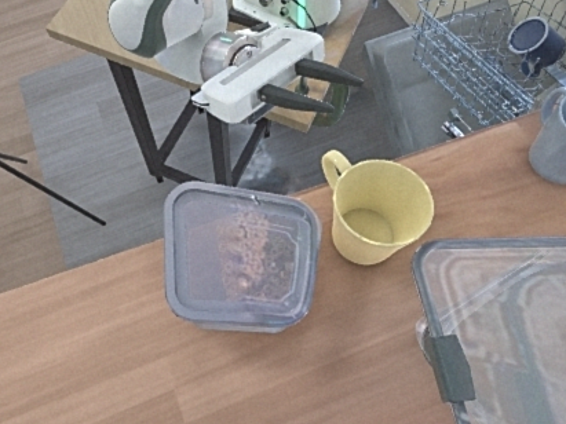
Depth estimate for the dishwasher rack near column 508, row 98, please. (Unit: m) Digits only.
1.3

Between the spot at column 344, row 80 and the spot at column 65, row 95, which is further from where the shot was taken?
spot at column 65, row 95

Would you say the yellow mug near column 395, row 208 lies more than 0.33 metres from where the camera is?
yes

Do you think the spot at column 263, row 55 or the spot at column 76, row 81 is closer to the camera?
spot at column 263, row 55

Would you say the spot at column 504, row 29 sits under 0.87 metres away from the camera?
no

How much more depth does the spot at column 101, row 84 have than the spot at column 329, row 66 in m? Digits only.
1.2

How far would I have to move to get from the spot at column 76, row 81 to the yellow mug near column 395, row 208 in a straight line in m? Digits only.
1.7

I'd like to know the distance between the dishwasher rack near column 508, row 98 and the spot at column 101, row 84. (Unit: m) Digits only.
1.4

